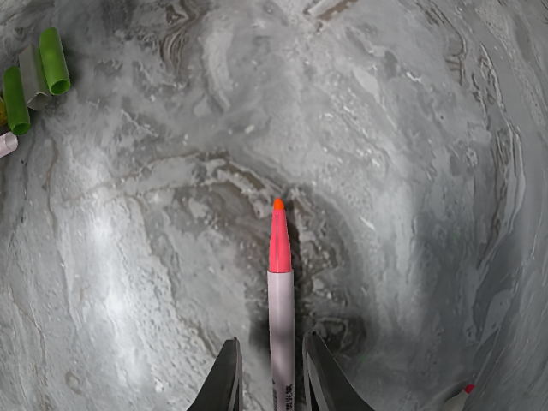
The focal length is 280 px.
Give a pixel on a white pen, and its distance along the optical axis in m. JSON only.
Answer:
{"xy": [277, 338], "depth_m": 0.099}

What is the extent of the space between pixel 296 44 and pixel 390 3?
0.062 metres

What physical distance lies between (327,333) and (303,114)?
0.301ft

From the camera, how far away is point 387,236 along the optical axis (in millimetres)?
111

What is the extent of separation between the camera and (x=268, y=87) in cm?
10.9

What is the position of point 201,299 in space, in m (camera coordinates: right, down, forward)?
(-0.029, 0.038, 0.107)

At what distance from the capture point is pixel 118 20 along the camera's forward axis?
106mm

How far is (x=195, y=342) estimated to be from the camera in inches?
4.17

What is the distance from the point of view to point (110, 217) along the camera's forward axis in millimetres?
105

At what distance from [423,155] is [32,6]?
0.821ft

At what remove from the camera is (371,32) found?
0.368 feet

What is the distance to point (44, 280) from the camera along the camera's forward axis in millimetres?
102

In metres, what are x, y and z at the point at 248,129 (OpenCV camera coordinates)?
(-0.010, -0.030, 0.108)

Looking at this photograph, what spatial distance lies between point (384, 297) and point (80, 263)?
0.445 feet

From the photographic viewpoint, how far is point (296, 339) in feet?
0.355
